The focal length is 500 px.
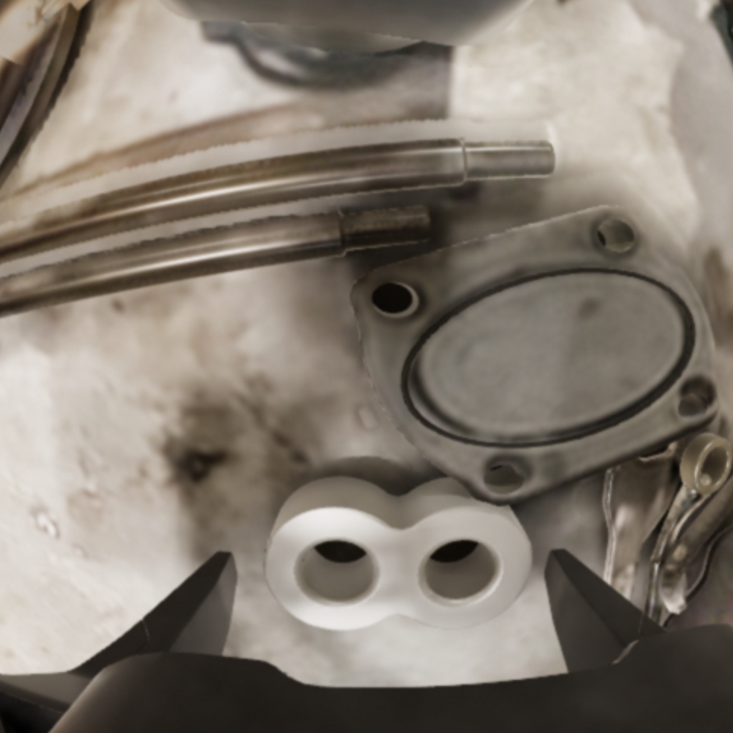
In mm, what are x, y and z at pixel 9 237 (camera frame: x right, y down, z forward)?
(-108, -39, 122)

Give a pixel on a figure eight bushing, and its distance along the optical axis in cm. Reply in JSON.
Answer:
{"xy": [387, 545], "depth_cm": 12.6}

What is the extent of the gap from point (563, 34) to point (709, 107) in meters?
0.057

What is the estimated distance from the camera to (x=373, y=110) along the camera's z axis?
0.421 ft

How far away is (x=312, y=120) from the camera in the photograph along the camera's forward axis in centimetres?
12.9

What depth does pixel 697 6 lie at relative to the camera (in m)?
0.118

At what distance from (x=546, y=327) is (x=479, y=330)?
0.057 ft

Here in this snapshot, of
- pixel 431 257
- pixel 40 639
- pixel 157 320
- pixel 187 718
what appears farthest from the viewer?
pixel 40 639

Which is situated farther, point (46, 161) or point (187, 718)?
point (46, 161)

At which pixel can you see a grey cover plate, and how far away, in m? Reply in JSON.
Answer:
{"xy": [493, 379], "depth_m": 0.122}

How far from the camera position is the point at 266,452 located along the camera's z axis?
14.5cm

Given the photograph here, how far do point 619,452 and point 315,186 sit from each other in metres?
0.108

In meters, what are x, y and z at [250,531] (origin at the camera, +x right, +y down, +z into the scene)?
(-0.037, 0.052, 0.149)

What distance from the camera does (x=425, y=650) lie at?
0.514 feet

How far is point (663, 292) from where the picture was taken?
11.8 cm

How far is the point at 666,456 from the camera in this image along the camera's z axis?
139 mm

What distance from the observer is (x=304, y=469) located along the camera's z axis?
146 millimetres

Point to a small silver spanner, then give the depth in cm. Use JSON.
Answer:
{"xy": [692, 463], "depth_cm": 12.9}

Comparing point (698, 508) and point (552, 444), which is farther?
point (698, 508)

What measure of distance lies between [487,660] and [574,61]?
0.204 metres
